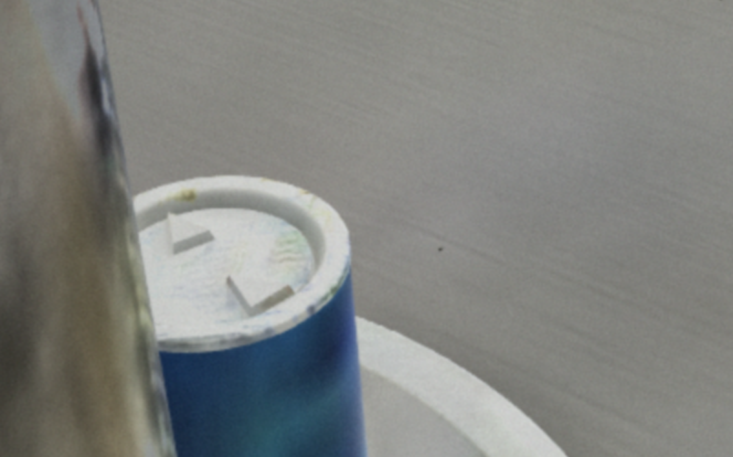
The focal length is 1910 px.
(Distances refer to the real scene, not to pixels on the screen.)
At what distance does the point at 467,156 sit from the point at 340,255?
0.190 meters

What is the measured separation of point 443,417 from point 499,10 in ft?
0.622

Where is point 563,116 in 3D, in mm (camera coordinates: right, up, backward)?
(48, 28, -467)

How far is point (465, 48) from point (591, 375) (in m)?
0.136

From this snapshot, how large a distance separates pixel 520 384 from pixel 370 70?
0.432 ft

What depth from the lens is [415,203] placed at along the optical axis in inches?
17.36

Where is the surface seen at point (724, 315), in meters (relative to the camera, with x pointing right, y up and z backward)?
(0.075, -0.018, -0.399)

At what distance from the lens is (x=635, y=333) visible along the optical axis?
39.6cm

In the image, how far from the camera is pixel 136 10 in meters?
0.527

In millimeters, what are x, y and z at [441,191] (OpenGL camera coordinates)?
(17, 9, -444)

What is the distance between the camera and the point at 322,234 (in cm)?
27.3

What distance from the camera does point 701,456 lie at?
365 mm

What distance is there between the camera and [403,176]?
45.0cm

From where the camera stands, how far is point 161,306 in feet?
0.870

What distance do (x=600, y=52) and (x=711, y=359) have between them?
0.126 metres

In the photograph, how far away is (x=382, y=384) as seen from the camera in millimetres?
359

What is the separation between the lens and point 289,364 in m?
0.262
